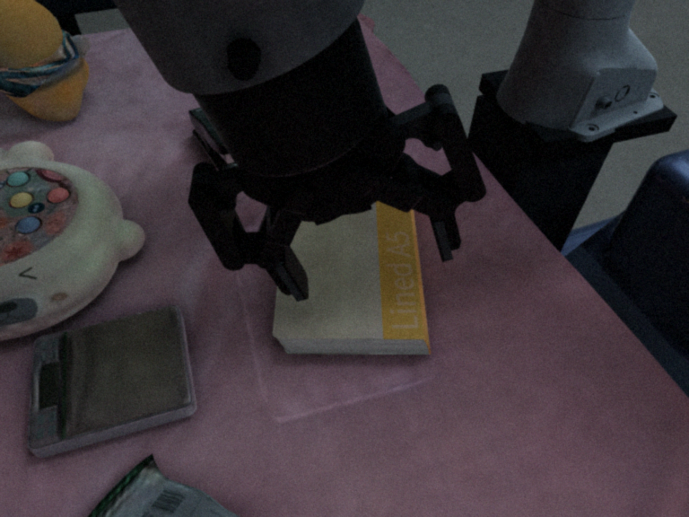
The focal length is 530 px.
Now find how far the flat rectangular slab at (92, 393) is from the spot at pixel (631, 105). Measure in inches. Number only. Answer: 28.6
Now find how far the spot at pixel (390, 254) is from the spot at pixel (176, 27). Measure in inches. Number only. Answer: 15.2
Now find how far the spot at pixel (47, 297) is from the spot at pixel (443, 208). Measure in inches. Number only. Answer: 15.4
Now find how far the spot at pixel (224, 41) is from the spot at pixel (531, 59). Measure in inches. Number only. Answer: 23.2
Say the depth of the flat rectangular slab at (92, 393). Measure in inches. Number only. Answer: 17.4
